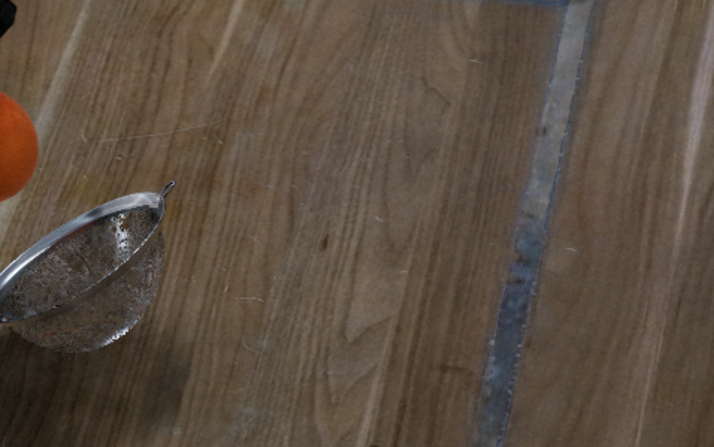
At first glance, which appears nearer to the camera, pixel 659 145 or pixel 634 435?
pixel 634 435

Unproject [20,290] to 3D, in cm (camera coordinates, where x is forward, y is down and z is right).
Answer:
(323.7, 4.4, -22.2)

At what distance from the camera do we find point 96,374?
3.156 meters

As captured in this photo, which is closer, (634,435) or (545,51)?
(634,435)

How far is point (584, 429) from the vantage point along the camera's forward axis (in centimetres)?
312.0

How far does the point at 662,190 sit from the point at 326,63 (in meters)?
0.282

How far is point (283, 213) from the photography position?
3328 millimetres

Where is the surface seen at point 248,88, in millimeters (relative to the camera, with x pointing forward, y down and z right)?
(3465, -95, -77)

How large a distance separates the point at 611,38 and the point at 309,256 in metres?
0.371

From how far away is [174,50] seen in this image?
350.8cm

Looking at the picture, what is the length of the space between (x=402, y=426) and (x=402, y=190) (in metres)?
0.284

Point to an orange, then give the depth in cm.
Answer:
(20, 138), 308.4 cm

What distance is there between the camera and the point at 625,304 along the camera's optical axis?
3.246 m

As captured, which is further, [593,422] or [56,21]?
[56,21]

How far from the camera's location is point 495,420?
123.06 inches

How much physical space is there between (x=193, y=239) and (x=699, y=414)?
1.254ft

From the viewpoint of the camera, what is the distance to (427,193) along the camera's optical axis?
3.355m

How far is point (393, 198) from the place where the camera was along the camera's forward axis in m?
3.349
